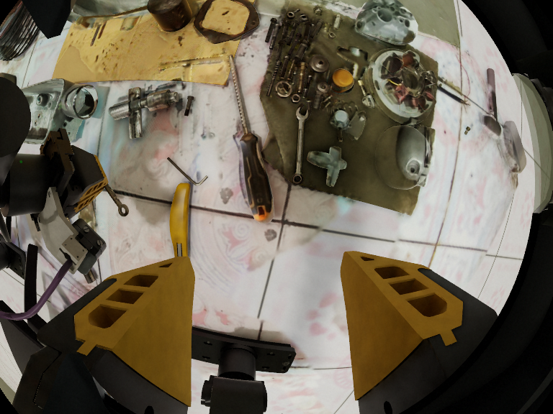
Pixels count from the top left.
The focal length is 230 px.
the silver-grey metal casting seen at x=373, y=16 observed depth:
22.1 cm.
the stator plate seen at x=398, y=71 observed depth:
26.2 cm.
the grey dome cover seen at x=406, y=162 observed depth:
26.4 cm.
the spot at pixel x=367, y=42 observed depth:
26.6 cm.
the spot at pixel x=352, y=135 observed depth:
29.1 cm.
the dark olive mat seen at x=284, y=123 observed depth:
28.5 cm.
